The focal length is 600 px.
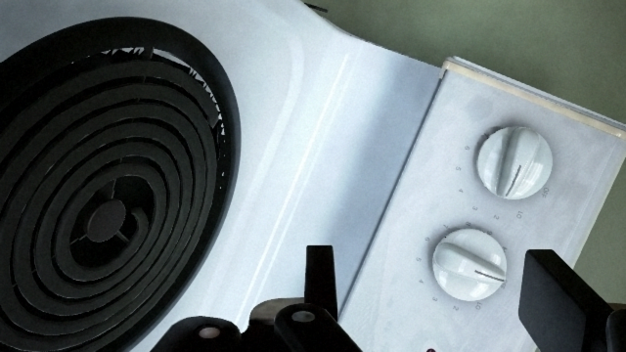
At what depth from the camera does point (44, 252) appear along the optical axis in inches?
12.60

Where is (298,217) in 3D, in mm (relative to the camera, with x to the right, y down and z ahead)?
(-12, 36, 521)

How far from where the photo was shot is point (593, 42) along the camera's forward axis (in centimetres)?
55.3

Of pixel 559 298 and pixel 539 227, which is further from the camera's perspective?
pixel 539 227

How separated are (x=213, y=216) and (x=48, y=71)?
0.20m

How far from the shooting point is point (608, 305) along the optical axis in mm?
133

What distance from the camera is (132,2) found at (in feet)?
1.03

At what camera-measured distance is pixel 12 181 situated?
0.936 feet

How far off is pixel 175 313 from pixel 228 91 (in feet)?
0.60

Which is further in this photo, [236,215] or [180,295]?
[236,215]

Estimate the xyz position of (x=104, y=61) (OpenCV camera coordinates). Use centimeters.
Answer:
(-11.3, -6.2, 32.5)

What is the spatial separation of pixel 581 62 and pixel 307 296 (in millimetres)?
508

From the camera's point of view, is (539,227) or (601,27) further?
(601,27)

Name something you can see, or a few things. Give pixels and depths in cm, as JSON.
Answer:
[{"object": "stove knob", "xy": [467, 264], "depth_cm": 40.0}]

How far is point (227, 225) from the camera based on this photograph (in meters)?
0.48

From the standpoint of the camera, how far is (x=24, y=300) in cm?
36.0

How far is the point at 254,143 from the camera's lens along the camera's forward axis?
470mm

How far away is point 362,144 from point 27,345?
28.9 cm
